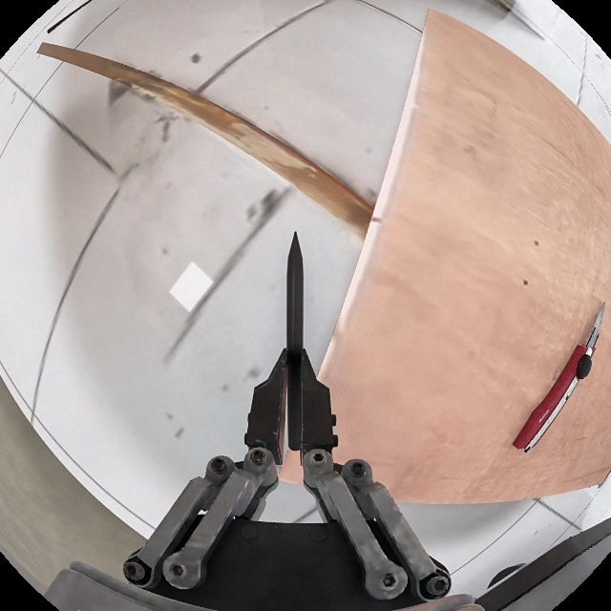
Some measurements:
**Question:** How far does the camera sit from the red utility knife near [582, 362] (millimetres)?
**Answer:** 161

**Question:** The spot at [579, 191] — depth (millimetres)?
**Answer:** 163

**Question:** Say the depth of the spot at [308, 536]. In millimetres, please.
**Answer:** 56

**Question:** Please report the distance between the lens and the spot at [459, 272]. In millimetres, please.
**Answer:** 173

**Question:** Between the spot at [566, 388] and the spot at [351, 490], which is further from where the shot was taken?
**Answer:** spot at [566, 388]

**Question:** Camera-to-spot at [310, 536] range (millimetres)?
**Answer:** 56

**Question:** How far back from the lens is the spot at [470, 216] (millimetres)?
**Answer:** 169

